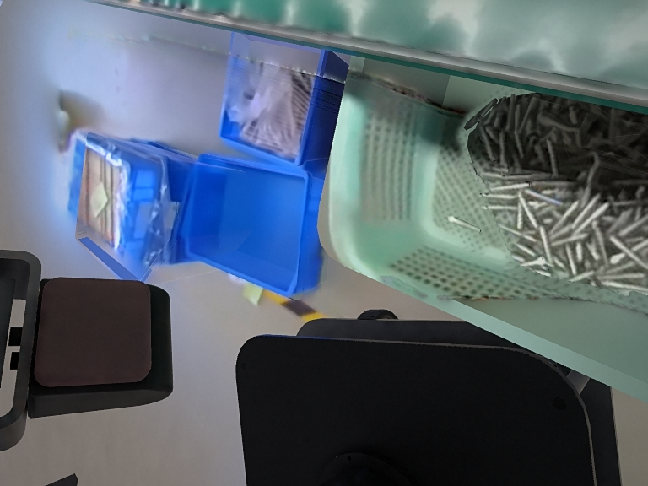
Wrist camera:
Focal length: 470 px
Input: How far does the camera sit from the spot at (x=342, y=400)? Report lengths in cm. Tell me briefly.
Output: About 64.9 centimeters from the camera.
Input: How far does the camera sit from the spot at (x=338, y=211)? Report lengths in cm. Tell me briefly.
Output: About 29.9 centimeters from the camera.
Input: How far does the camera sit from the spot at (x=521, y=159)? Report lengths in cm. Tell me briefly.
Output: About 28.1 centimeters from the camera.
